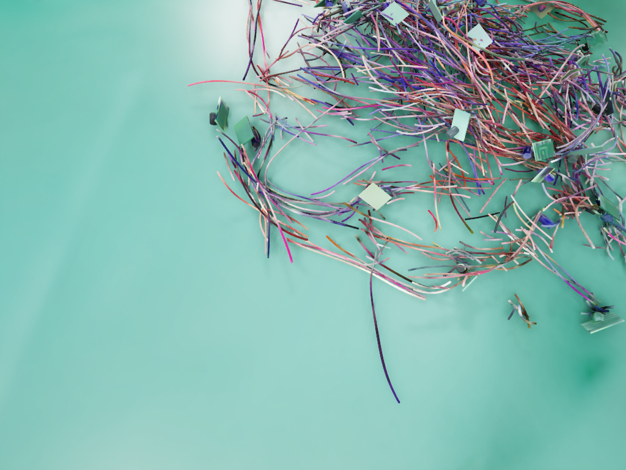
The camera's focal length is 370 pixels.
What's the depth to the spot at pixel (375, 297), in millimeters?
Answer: about 282 millimetres
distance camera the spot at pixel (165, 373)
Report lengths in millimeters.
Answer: about 252 millimetres
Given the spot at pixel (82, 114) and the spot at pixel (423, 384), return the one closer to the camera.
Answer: the spot at pixel (423, 384)
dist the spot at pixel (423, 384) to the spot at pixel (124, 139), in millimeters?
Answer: about 302 millimetres
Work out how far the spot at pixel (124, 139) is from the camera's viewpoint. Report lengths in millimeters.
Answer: about 308 millimetres
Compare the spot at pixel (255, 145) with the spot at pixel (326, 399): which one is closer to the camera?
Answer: the spot at pixel (326, 399)
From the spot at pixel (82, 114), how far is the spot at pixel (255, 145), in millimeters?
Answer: about 149 millimetres
